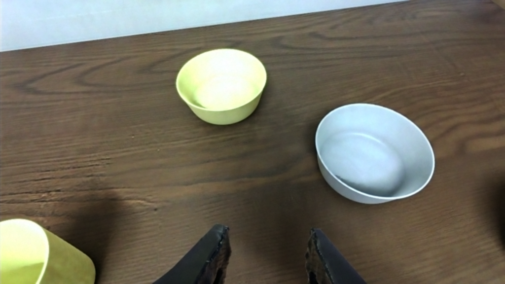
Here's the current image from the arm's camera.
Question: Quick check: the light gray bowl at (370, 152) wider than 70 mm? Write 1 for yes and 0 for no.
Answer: 1

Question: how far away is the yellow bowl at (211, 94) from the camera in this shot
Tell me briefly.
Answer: The depth is 377 mm.

